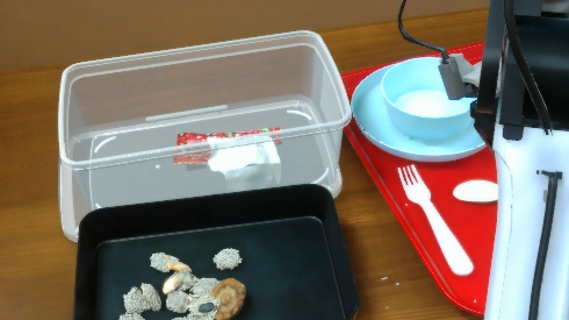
The white spoon at column 480, row 191 lies at roughly 36 inches from the camera.
For point column 113, row 246 versus point column 458, row 41, the deeper object is point column 458, row 41.
The vector from the white fork at column 460, row 265 to the white spoon at column 480, row 191 has a length of 5 inches.
The depth gap between point column 223, row 308 and the farther point column 441, row 118 is 6 inches.
Along the camera's viewing axis, the white fork at column 460, row 265 is 33 inches out.
